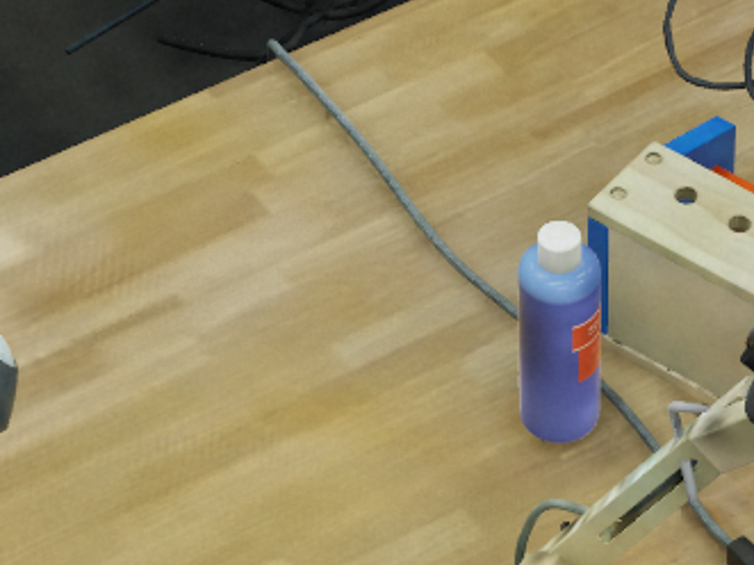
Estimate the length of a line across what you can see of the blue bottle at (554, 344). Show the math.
True span ≈ 5.0 cm
Opposite edges: (519, 344), (600, 344)
Span in the image = 600 - 519 = 81 px
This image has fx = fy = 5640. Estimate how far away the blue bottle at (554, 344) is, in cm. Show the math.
Depth = focal length × true span / span in the image = 5640 × 5.0 / 81 = 348.1 cm
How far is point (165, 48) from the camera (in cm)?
480.4
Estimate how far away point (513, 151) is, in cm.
366.9
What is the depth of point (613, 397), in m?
3.521
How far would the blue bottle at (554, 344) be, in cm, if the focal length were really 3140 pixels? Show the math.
Depth = focal length × true span / span in the image = 3140 × 5.0 / 81 = 193.8 cm
